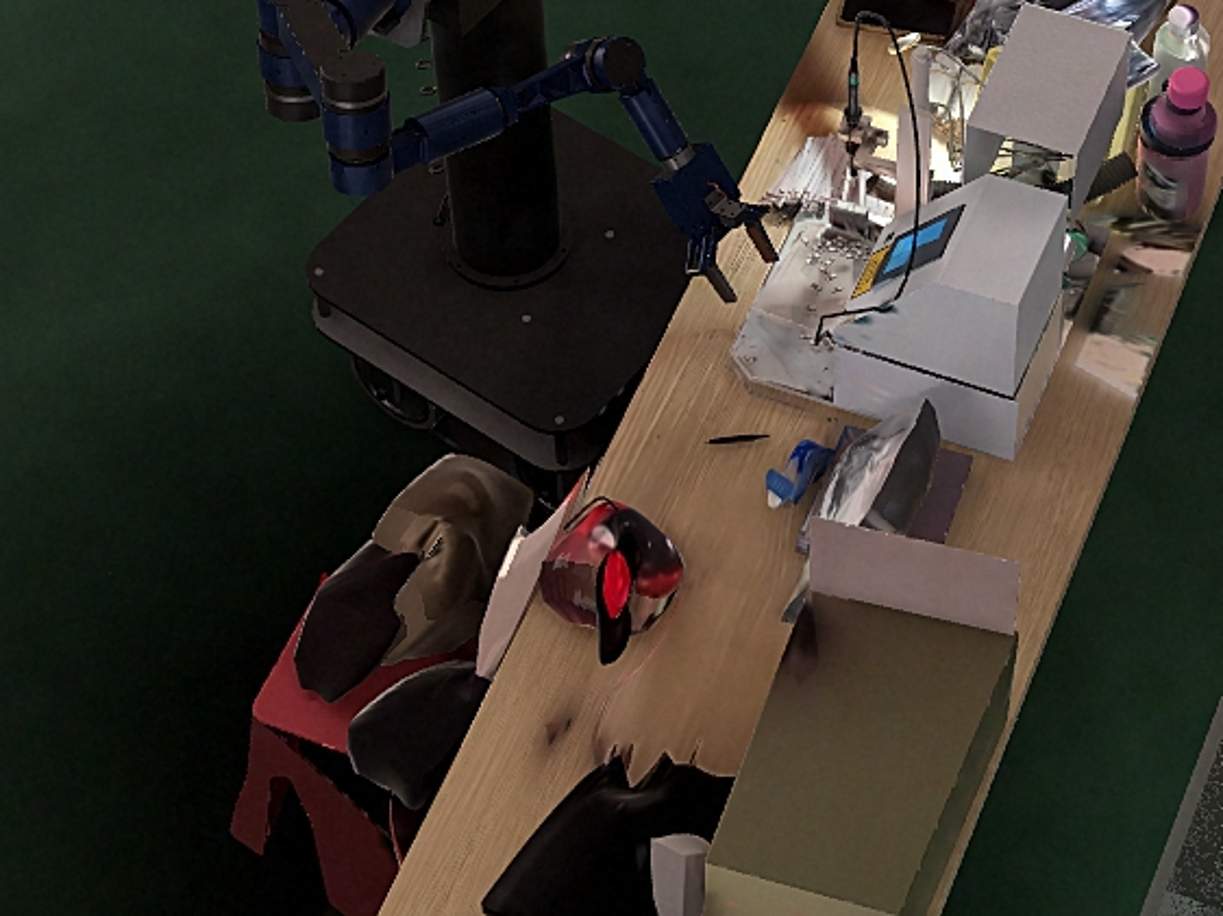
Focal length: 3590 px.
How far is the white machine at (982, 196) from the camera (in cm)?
453.2
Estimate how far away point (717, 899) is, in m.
4.032
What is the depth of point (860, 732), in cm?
406.6
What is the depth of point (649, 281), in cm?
521.4
